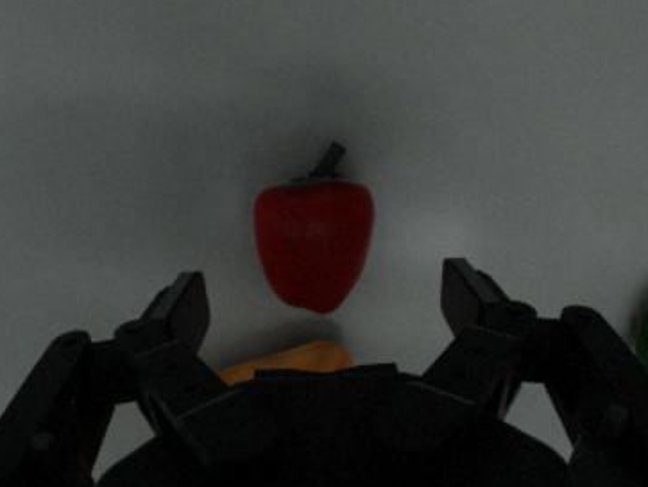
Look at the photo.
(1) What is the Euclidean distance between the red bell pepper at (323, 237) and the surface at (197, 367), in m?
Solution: That's roughly 0.116 m.
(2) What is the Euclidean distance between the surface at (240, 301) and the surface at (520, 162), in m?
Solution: That's roughly 0.197 m.
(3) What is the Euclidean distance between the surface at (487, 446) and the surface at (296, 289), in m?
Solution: That's roughly 0.147 m.
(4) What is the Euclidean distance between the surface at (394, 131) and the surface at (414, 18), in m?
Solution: That's roughly 0.067 m.
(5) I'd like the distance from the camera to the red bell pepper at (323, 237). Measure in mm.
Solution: Its depth is about 189 mm.
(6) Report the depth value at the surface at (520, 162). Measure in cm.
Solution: Approximately 24.1 cm.
